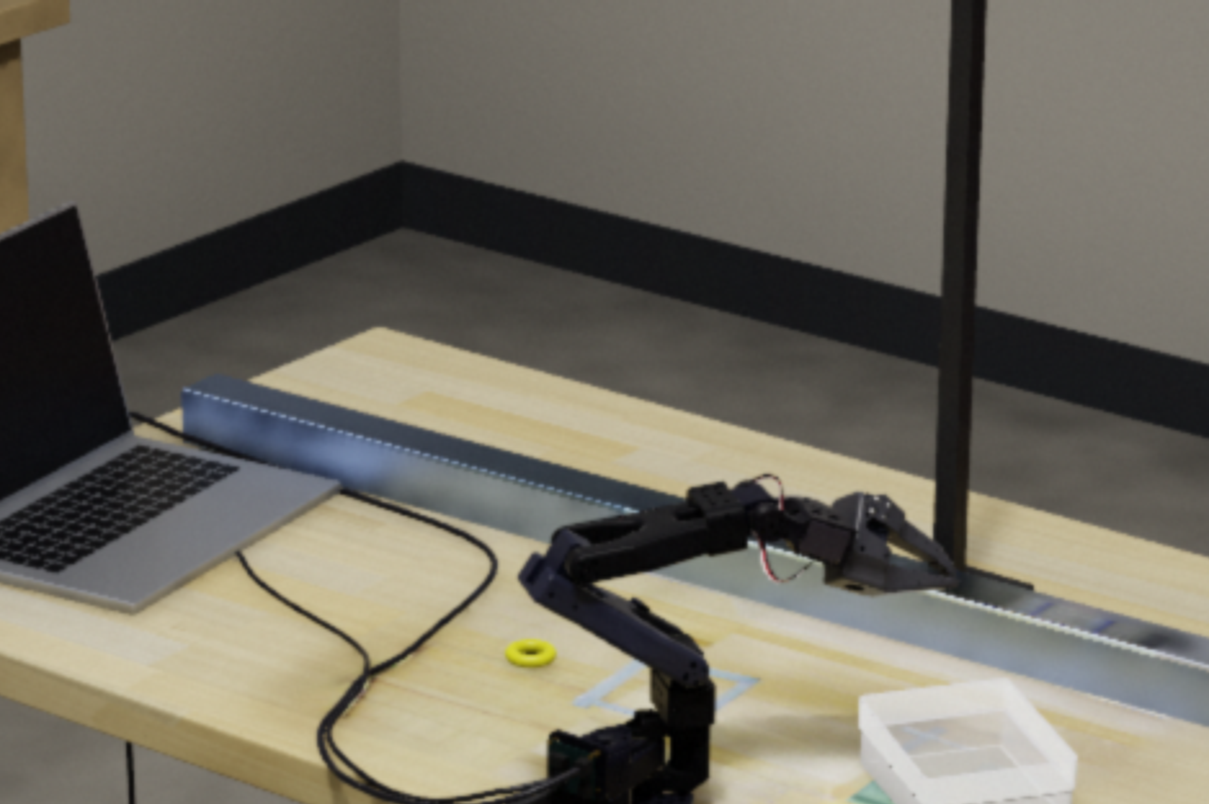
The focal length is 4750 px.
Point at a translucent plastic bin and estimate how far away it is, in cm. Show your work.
Position in the image: (924, 756)
Endpoints: (869, 773), (1069, 748)
Size in the image = √((1069 − 869)² + (773 − 748)²) = 202 px
Actual size ≈ 15.2 cm
Distance = focal length × actual size ÷ size in the image = 4750 × 15.2 ÷ 202 = 357.4 cm
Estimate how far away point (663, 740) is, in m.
3.395
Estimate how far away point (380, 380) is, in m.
4.227
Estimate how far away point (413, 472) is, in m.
3.937
